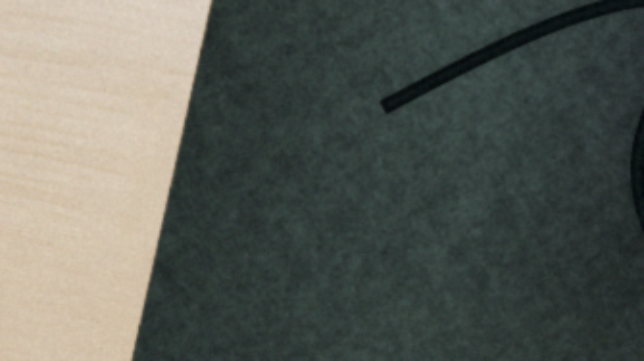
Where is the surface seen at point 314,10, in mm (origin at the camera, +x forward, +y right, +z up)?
(1190, -7, 145)

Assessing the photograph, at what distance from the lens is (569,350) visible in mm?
1228

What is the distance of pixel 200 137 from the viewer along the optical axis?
119.7 centimetres

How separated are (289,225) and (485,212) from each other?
0.169 meters

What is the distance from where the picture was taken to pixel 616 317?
1227 millimetres

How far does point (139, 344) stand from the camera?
1.212 meters

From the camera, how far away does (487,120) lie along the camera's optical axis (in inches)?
47.46

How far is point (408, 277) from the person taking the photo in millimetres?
1216

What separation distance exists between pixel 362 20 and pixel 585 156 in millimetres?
224

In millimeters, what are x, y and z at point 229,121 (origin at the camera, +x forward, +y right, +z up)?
(1196, -79, 50)

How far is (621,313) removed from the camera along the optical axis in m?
1.227

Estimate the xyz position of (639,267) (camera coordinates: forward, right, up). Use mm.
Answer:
(1224, 272, -75)

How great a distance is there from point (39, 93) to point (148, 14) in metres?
0.061

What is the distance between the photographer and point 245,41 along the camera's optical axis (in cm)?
119.0

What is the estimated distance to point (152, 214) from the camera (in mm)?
630

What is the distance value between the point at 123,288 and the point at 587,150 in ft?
2.178
